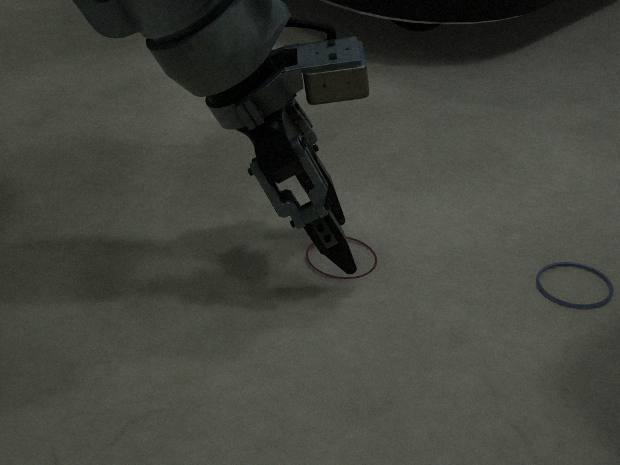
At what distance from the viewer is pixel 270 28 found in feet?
2.335

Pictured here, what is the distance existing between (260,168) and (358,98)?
7.9 cm

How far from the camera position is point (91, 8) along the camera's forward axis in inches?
26.73

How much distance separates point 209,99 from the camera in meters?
0.732

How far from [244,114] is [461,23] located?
0.461 metres

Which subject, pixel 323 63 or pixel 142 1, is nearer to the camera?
pixel 142 1

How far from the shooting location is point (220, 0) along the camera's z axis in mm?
674

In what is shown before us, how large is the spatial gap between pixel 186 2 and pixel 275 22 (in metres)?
0.077

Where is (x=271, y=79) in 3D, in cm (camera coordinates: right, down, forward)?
(-2.5, -9.9, 71.3)

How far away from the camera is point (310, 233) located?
75.2 cm

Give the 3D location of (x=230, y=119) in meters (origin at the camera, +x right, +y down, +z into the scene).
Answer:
(-0.052, -0.074, 0.723)

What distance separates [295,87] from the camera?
2.350 feet

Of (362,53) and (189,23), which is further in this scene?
(362,53)

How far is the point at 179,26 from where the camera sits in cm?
67.2

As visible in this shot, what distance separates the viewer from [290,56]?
0.742m

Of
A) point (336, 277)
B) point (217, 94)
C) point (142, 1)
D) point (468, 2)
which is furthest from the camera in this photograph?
point (468, 2)

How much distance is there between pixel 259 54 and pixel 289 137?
60 millimetres
